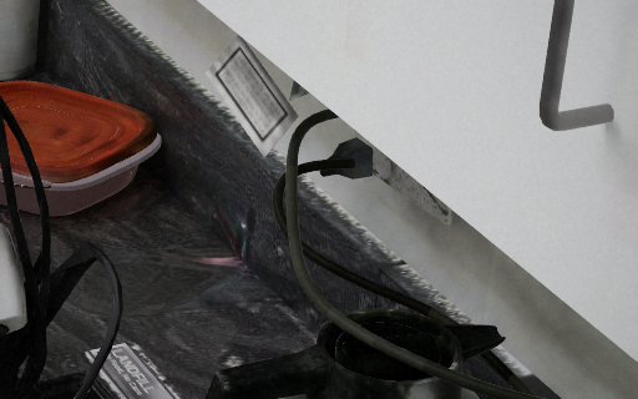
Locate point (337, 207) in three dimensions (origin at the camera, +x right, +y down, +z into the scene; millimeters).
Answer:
(14, 6, 1737)

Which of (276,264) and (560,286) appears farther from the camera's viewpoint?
(276,264)

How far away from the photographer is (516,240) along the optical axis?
0.934 meters

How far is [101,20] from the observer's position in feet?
6.598

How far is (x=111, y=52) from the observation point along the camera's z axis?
6.573 ft

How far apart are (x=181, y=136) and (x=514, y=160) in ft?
3.292

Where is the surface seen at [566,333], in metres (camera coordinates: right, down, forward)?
(0.163, 0.088, 1.506)

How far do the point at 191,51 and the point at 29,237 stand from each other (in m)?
0.211

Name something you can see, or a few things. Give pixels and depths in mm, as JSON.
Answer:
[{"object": "cord", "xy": [305, 251], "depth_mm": 1555}]

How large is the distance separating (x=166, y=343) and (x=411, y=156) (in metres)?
0.760

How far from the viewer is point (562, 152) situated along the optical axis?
35.26 inches

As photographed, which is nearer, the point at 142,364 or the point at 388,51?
the point at 388,51

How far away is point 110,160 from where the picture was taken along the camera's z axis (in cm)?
187.8

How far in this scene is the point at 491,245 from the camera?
5.140 feet

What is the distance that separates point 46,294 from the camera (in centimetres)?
133.7

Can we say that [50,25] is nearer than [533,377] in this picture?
No

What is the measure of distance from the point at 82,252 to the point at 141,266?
479mm

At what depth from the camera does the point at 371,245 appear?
5.542ft
